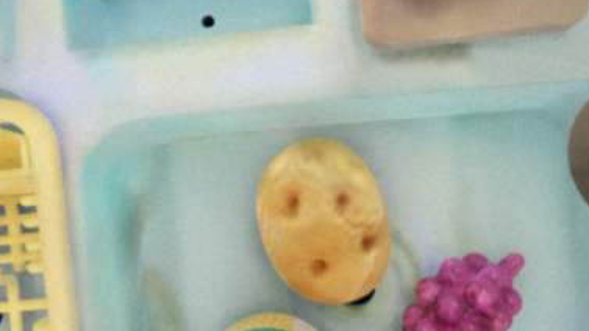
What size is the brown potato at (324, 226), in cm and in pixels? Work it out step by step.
True size ~ 7.0 cm
Opposite edges: (296, 142), (349, 301)
Size in the image = sqrt((349 - 296)**2 + (301 - 142)**2) = 168 px
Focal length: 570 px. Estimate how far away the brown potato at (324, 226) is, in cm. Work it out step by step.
Depth = focal length * true size / size in the image = 570 * 7.0 / 168 = 23.8 cm
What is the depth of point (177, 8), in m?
0.244
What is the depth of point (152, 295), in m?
0.265
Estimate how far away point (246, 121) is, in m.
0.234
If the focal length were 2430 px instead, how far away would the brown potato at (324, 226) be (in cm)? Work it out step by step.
Depth = focal length * true size / size in the image = 2430 * 7.0 / 168 = 101.2 cm
